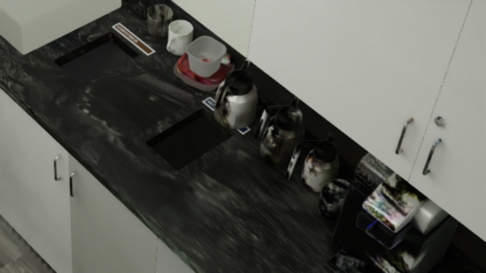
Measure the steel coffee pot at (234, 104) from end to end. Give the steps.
Real size ≈ 18.6 cm
Endpoints: (233, 128), (240, 69)
Apparent size = √((240 − 233)² + (128 − 69)²) = 59 px
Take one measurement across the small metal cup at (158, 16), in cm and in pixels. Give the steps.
Real size ≈ 11.4 cm
Endpoints: (154, 37), (162, 3)
Apparent size = √((162 − 154)² + (37 − 3)²) = 35 px
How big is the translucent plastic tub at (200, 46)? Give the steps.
Real size ≈ 12.3 cm
Endpoints: (195, 72), (212, 38)
Apparent size = √((212 − 195)² + (72 − 38)²) = 38 px
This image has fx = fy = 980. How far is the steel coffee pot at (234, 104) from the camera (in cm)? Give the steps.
Depth = focal length × real size ÷ apparent size = 980 × 18.6 ÷ 59 = 308.9 cm
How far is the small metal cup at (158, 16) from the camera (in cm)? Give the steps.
Depth = focal length × real size ÷ apparent size = 980 × 11.4 ÷ 35 = 319.2 cm
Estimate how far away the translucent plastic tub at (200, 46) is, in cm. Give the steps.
Depth = focal length × real size ÷ apparent size = 980 × 12.3 ÷ 38 = 317.2 cm
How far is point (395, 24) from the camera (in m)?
2.065
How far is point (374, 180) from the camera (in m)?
2.474
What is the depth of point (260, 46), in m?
2.443
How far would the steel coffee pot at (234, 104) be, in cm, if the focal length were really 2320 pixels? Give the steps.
Depth = focal length × real size ÷ apparent size = 2320 × 18.6 ÷ 59 = 731.4 cm
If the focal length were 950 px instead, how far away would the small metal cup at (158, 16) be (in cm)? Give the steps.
Depth = focal length × real size ÷ apparent size = 950 × 11.4 ÷ 35 = 309.4 cm
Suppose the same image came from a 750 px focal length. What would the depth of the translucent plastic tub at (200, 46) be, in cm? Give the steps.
Depth = focal length × real size ÷ apparent size = 750 × 12.3 ÷ 38 = 242.8 cm
